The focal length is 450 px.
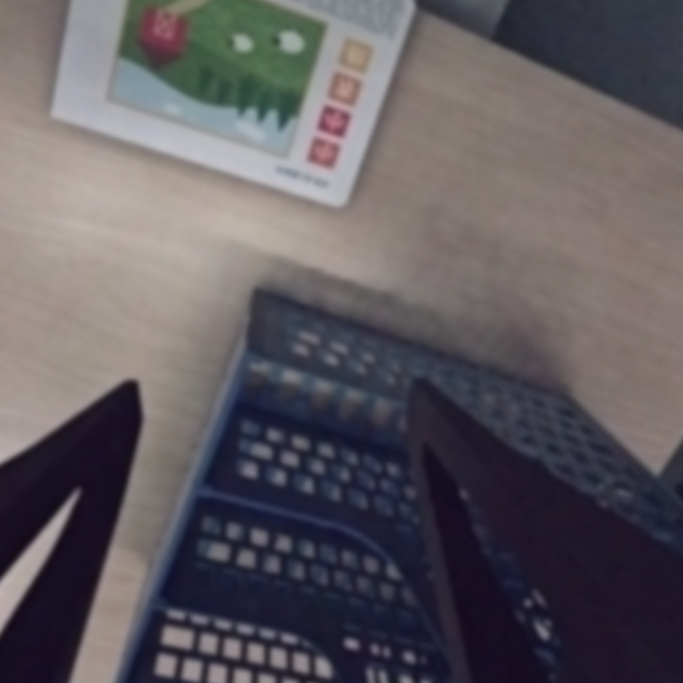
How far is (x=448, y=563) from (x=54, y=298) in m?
0.287

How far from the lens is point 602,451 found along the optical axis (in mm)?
342

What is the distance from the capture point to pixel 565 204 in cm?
30.0

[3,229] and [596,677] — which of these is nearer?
[596,677]

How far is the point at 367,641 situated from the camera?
13.09 inches

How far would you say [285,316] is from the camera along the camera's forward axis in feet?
0.909

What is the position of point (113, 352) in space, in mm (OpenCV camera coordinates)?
(-162, -3, 305)

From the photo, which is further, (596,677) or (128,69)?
(128,69)

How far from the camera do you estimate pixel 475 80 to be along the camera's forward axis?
0.252m

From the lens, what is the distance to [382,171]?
0.890 feet

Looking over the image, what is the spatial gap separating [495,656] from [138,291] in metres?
0.268

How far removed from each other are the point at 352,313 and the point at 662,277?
22.3 centimetres

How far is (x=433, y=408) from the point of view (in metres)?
0.102

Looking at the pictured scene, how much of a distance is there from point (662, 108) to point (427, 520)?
3.775ft

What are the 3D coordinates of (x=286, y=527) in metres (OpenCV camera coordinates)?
(-0.048, 0.123, 0.375)

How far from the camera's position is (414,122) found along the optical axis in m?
0.259
